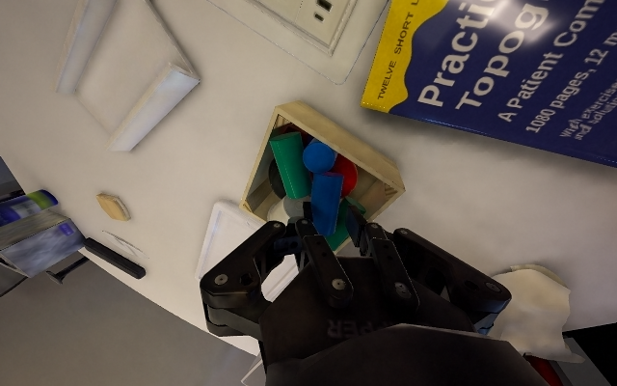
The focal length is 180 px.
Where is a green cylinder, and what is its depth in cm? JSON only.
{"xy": [300, 179], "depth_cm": 17.3}
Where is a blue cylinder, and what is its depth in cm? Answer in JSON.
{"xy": [322, 160], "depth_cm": 16.2}
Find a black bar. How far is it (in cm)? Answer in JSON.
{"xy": [127, 268], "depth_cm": 56.5}
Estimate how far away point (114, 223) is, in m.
0.48
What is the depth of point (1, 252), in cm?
44.0
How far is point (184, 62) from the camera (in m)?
0.21
